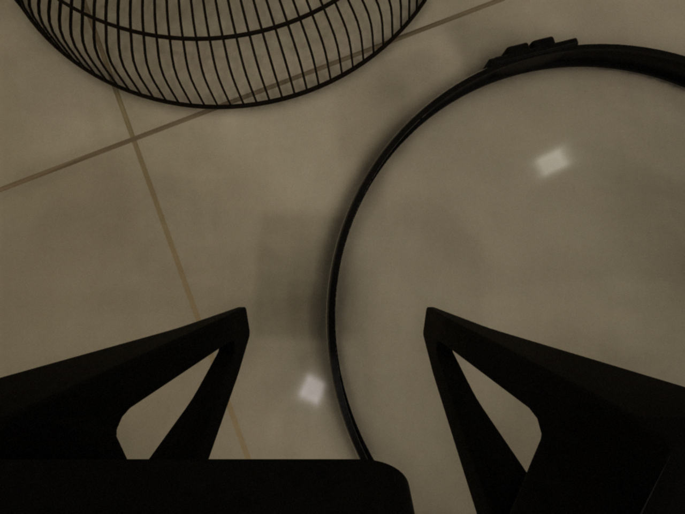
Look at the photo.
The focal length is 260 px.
Which sits further from the lens, the black ring near (576, 57) or the surface at (611, 405)?
The black ring near (576, 57).

Is the separation between the surface at (210, 378) and the camera under 5.1 centimetres? Answer yes or no.
No.

Please tell me the depth of the surface at (449, 353) as seen from the camera. (in centimeters) Round it.
10 centimetres.

The black ring near (576, 57) is how far from the surface at (611, 405)? (in centimeters) Round it.
22 centimetres.

